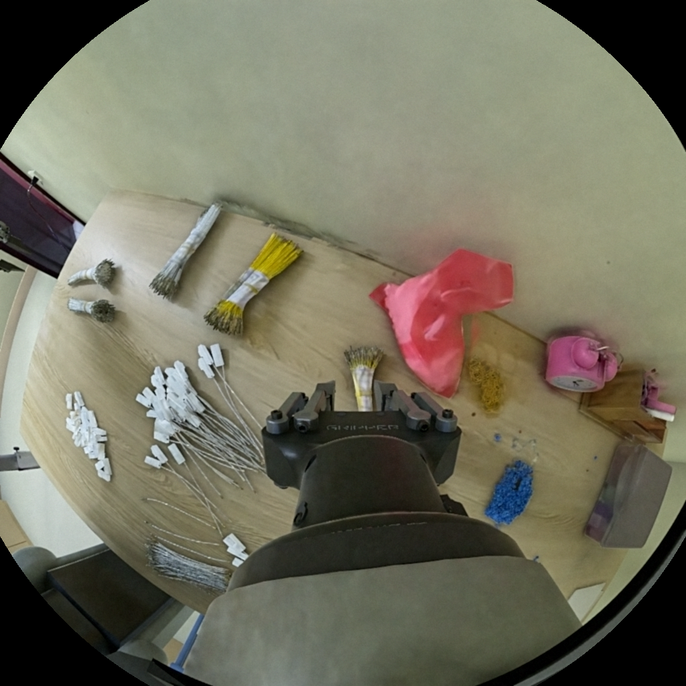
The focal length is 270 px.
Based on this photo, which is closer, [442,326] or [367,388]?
[442,326]

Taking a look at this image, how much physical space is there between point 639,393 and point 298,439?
405 mm

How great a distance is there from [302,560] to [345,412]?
10.7 centimetres

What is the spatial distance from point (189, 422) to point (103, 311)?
0.22m

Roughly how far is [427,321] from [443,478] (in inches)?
5.93

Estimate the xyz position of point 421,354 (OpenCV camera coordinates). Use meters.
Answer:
(0.078, 0.011, 0.263)

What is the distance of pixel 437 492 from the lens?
0.218 feet

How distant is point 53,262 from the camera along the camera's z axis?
2.723 feet

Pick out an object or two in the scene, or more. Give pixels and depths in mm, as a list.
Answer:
- red plastic bag [418, 332]: 252 mm
- pink alarm clock [567, 369]: 237 mm

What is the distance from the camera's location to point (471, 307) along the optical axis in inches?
9.28

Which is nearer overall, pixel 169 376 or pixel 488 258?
pixel 488 258

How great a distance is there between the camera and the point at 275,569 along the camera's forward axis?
31mm

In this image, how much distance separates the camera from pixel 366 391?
0.934 feet

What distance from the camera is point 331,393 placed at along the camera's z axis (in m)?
0.17

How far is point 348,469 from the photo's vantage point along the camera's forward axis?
0.230ft

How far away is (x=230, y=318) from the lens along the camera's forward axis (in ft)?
0.90

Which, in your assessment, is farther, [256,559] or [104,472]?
[104,472]

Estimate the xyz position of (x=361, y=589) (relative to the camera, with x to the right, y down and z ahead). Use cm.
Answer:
(0.2, 2.9, 2.3)
